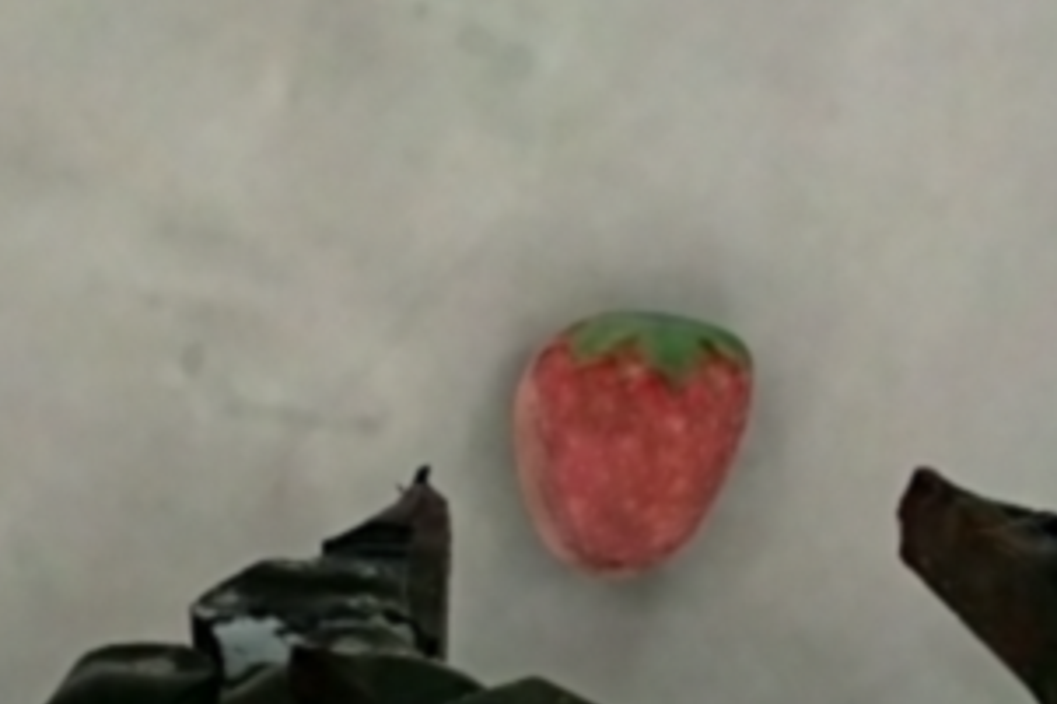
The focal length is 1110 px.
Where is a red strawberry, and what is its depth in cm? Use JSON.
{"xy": [614, 422], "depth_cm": 21.2}
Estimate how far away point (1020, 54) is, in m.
0.25
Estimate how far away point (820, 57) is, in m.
0.25
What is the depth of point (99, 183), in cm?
25.4
